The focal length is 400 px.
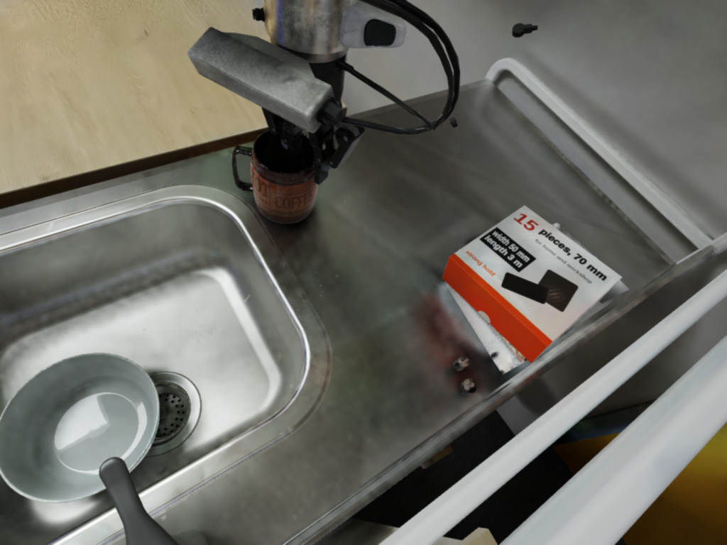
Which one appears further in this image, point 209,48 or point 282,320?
point 282,320

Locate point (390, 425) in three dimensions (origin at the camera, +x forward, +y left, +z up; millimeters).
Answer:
(484, -33, -185)

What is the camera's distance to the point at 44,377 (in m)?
0.522

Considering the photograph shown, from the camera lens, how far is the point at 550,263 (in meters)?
0.533

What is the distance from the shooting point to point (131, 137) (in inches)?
24.40

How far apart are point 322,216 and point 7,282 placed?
434mm

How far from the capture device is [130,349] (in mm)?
613

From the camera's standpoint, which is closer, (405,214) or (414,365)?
(414,365)

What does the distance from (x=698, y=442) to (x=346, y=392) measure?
41.1 centimetres

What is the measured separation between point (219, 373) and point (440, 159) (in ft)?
1.726

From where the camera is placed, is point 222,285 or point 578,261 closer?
point 578,261

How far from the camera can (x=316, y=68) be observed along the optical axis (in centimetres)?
37.9

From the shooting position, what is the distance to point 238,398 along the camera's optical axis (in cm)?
60.6

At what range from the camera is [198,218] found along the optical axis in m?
0.621

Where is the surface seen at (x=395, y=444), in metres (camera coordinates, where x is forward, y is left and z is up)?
(0.474, -0.037, -0.204)

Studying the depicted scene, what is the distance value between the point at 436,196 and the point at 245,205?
31.4 cm

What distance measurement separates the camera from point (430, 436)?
48.5 centimetres
